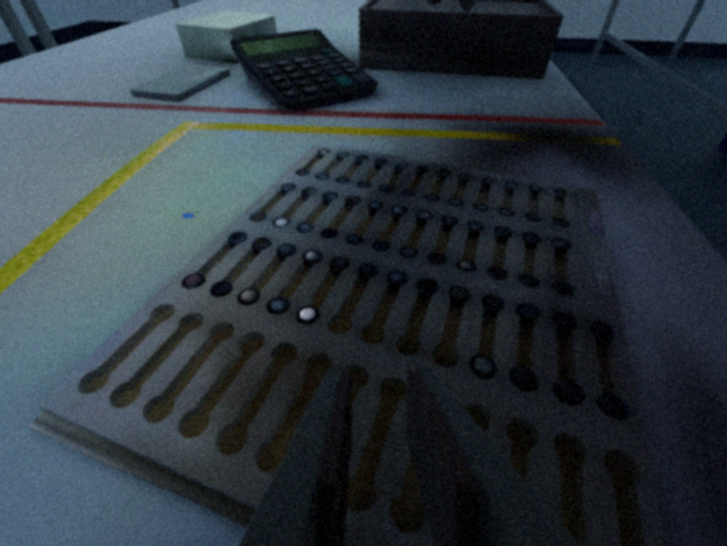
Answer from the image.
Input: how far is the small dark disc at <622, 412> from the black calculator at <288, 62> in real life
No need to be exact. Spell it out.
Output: forty-three centimetres
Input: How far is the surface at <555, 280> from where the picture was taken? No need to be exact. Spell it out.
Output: eighteen centimetres
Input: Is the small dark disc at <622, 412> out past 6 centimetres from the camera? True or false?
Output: true
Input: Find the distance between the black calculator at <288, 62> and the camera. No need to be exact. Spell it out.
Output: forty centimetres
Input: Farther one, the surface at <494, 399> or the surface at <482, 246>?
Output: the surface at <482, 246>
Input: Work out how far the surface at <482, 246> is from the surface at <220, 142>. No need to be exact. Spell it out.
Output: twenty-four centimetres
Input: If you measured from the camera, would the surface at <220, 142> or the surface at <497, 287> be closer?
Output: the surface at <497, 287>
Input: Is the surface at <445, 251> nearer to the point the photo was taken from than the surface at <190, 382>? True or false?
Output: false
